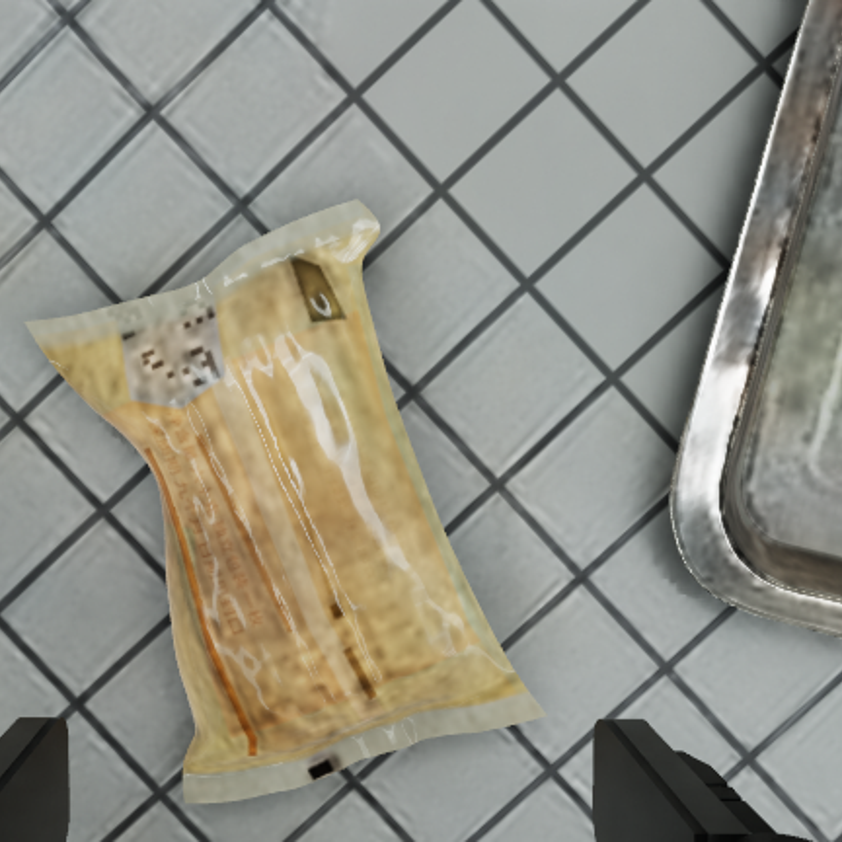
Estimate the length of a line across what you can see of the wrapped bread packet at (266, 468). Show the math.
Physical span ≈ 14.6 cm
Endpoints: (201, 278), (365, 757)
Span in pixels = sqrt((365 - 201)^2 + (757 - 278)^2) = 506 px
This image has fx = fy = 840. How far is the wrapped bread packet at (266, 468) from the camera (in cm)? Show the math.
Distance from the camera = focal length * physical span / span in pixels = 840 * 14.6 / 506 = 24.2 cm
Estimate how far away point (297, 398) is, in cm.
22.3
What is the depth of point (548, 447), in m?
0.255
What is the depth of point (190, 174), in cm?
25.4
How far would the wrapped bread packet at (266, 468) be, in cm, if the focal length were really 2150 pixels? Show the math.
Distance from the camera = focal length * physical span / span in pixels = 2150 * 14.6 / 506 = 62.0 cm
